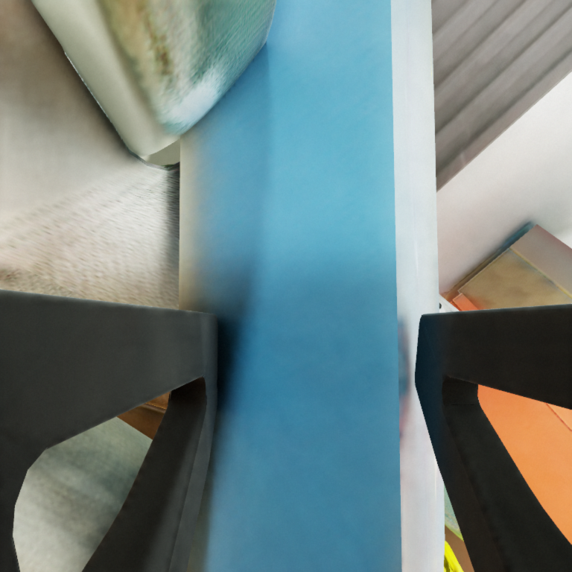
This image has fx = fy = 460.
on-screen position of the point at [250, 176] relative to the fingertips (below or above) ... Above.
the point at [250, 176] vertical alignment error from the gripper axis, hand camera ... 0.03 m up.
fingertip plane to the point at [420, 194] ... 0.05 m.
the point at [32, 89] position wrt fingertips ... 0.05 m left / 0.05 m up / 0.02 m forward.
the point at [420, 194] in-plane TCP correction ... 0.03 m right / 0.02 m up.
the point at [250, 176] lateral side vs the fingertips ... Left.
